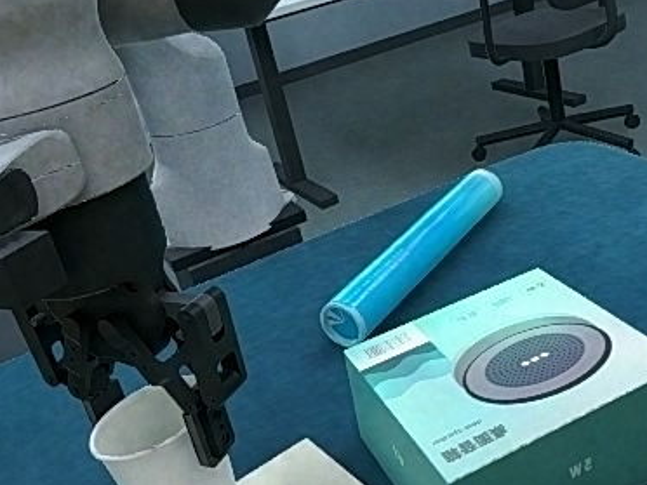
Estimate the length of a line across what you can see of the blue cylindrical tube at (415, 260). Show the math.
Actual span ≈ 4.3 cm
Edges: (396, 241), (428, 272)
Span in the image = sqrt((428 - 396)^2 + (272 - 241)^2) = 45 px
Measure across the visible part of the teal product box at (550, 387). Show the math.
Actual span ≈ 19.1 cm
Edges: (388, 475), (646, 336)
Span in the image = sqrt((646 - 388)^2 + (475 - 336)^2) = 293 px
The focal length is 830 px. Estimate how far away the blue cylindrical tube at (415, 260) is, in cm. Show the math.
Depth = focal length * actual span / span in the image = 830 * 4.3 / 45 = 79.3 cm
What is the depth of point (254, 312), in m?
0.836
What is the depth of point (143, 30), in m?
0.454
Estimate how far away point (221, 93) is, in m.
0.954
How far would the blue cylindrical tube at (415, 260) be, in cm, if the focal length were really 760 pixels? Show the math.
Depth = focal length * actual span / span in the image = 760 * 4.3 / 45 = 72.6 cm
